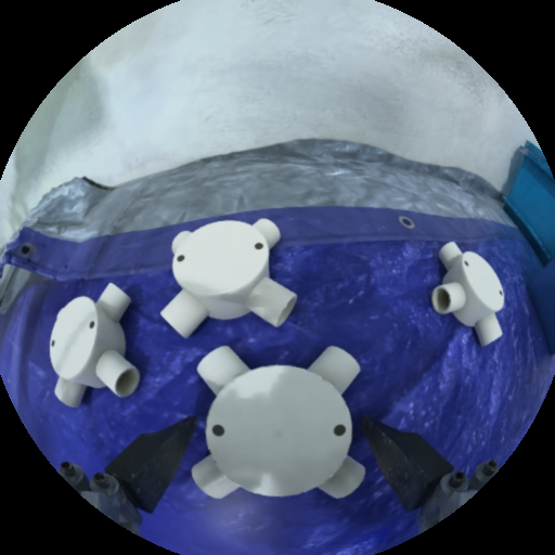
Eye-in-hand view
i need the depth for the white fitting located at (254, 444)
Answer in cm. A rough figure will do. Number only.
7
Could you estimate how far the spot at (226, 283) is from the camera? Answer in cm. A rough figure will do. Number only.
11
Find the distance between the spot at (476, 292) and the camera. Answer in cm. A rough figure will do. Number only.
11
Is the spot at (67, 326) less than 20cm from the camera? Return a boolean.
True
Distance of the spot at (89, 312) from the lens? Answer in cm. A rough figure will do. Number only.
10
